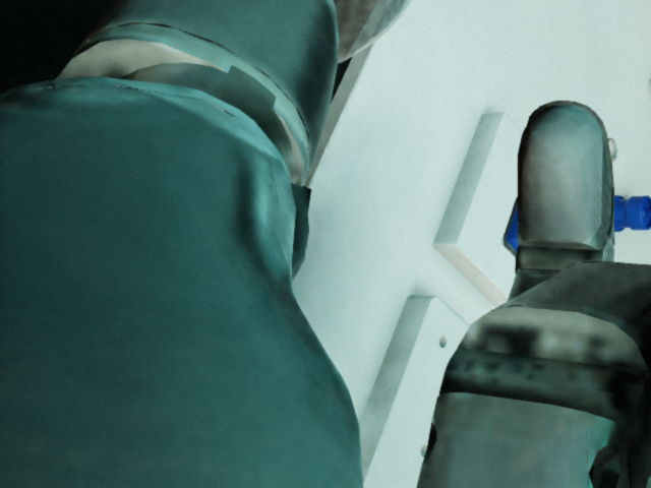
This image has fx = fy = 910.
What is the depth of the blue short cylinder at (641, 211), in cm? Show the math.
True size ~ 1.3 cm
Endpoints: (641, 196), (641, 230)
Size in pixels = 230 - 196 = 34 px
Depth = focal length * true size / size in pixels = 910 * 1.3 / 34 = 34.8 cm
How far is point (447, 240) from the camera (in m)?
0.264
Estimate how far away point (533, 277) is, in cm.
14.6
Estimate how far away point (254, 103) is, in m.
0.074
